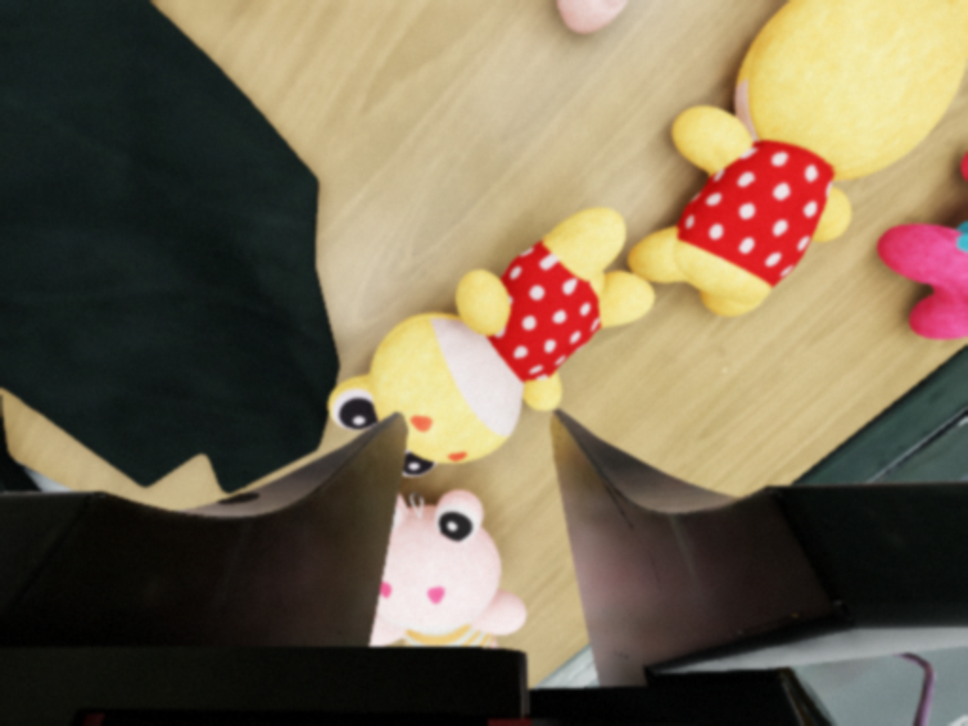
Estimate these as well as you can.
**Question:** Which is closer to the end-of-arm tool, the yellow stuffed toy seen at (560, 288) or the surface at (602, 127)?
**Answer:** the yellow stuffed toy seen at (560, 288)

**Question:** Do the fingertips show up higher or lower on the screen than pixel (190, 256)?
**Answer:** lower

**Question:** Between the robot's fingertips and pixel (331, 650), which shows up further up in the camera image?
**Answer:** the robot's fingertips

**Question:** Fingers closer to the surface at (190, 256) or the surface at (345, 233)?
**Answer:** the surface at (345, 233)

